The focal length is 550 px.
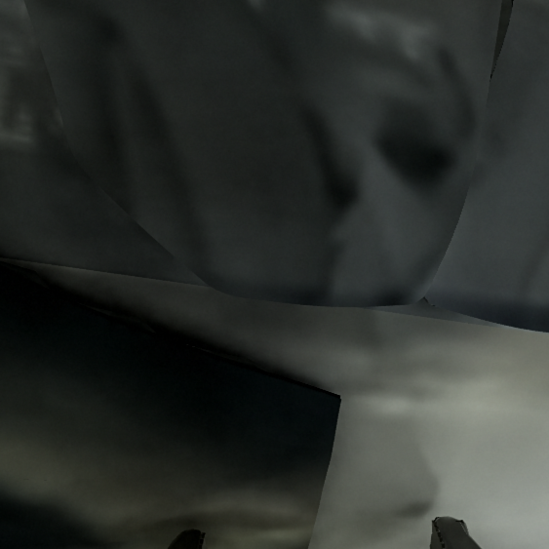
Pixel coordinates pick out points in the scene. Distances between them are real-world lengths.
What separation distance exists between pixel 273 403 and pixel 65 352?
1.06 inches

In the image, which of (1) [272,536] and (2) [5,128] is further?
(1) [272,536]

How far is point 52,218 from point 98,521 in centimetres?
4.9

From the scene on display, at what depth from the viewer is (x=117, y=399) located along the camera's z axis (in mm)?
71

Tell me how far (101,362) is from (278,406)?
0.078ft

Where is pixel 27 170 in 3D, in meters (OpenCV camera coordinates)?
(-0.028, -0.012, 0.064)

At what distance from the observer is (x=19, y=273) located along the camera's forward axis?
6.3cm

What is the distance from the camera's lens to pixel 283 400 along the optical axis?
0.07m

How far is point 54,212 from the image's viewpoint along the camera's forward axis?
0.216ft

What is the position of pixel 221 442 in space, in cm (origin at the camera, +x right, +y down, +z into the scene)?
(-0.7, 2.4, 7.8)

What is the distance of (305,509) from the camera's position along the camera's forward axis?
9.3cm

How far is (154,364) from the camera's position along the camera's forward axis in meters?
0.07

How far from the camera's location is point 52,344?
6.6cm

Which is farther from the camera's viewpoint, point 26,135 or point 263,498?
point 263,498

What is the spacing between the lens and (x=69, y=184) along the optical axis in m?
0.07

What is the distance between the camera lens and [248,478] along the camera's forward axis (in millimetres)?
83

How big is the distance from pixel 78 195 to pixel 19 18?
0.062 feet

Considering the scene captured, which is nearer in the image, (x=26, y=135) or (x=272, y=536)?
(x=26, y=135)

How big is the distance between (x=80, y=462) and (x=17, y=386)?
0.02m

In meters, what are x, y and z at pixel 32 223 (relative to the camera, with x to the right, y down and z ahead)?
(-0.028, -0.006, 0.066)

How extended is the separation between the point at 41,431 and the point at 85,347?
1.8 centimetres
